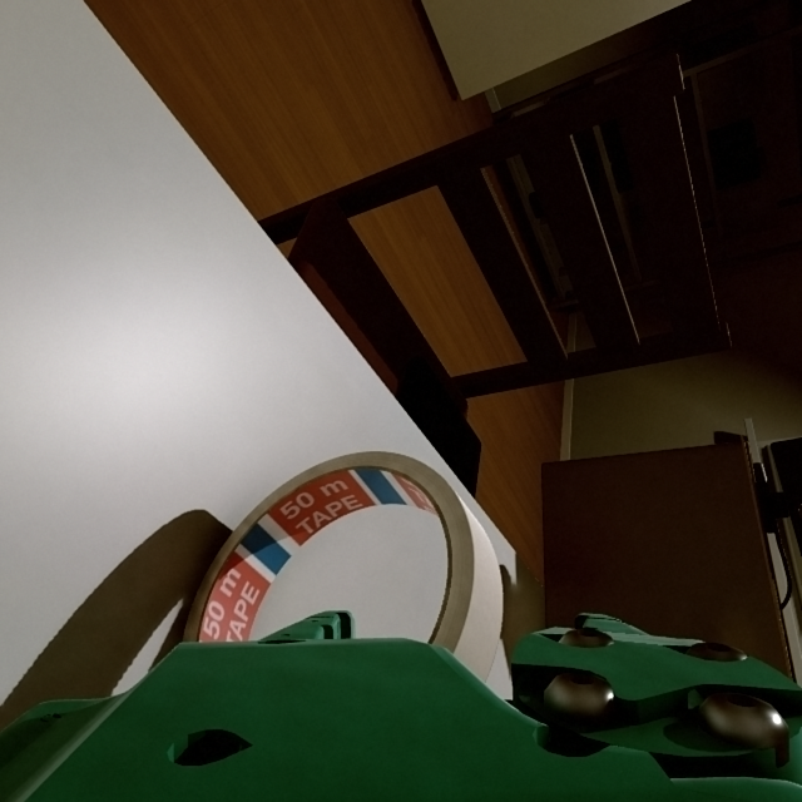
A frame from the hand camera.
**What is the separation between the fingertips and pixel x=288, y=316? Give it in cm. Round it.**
16 cm.

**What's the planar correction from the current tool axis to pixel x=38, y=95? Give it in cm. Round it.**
10 cm left; 13 cm up.

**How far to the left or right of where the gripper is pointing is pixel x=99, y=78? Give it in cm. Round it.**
10 cm left.

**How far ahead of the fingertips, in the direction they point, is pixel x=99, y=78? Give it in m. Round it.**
0.06 m.

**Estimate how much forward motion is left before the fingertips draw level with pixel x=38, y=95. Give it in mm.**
37 mm.

